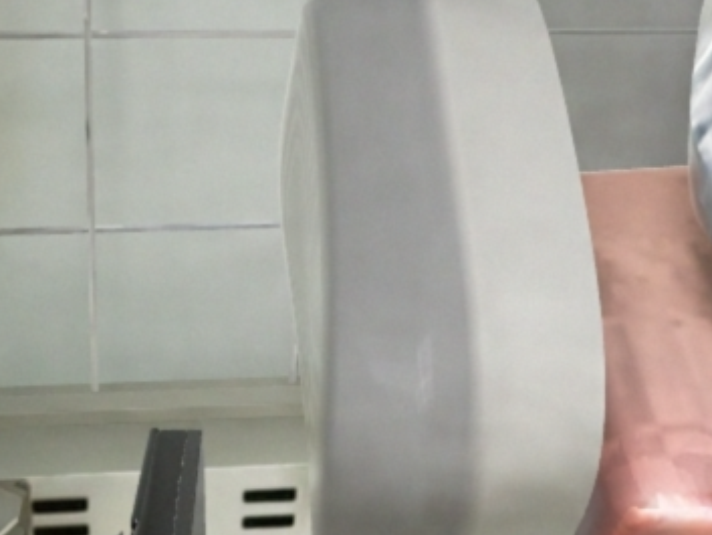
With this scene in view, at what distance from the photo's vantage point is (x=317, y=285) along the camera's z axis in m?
0.235

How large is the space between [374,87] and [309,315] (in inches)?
1.93

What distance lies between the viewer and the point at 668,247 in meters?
0.276

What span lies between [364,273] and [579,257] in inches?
1.46

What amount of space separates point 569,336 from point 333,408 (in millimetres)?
40

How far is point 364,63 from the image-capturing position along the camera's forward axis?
244 mm

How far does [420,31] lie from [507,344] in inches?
2.92

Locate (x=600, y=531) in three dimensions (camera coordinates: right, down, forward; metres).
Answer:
(0.046, 0.050, 0.237)

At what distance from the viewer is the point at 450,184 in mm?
221

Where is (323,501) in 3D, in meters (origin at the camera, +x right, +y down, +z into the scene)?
(-0.006, 0.040, 0.215)

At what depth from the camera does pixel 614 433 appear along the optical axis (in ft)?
0.782

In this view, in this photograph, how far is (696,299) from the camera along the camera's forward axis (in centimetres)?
26.4

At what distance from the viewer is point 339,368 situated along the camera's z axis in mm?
205

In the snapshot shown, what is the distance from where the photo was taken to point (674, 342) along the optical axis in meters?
0.255
